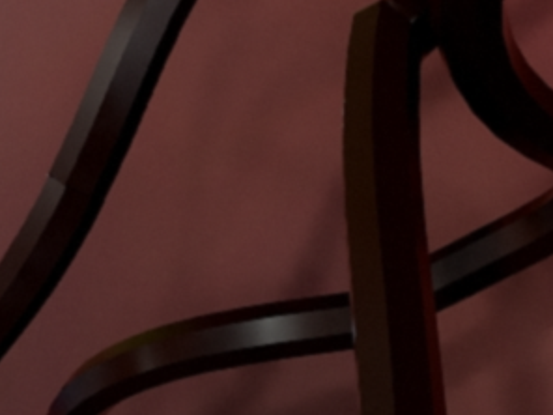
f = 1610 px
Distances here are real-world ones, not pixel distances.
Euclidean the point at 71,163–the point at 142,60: 0.9 cm.
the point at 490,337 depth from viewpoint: 14.5 cm.
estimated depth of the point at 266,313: 12.6 cm.
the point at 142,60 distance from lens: 11.5 cm.
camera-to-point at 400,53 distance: 9.4 cm.
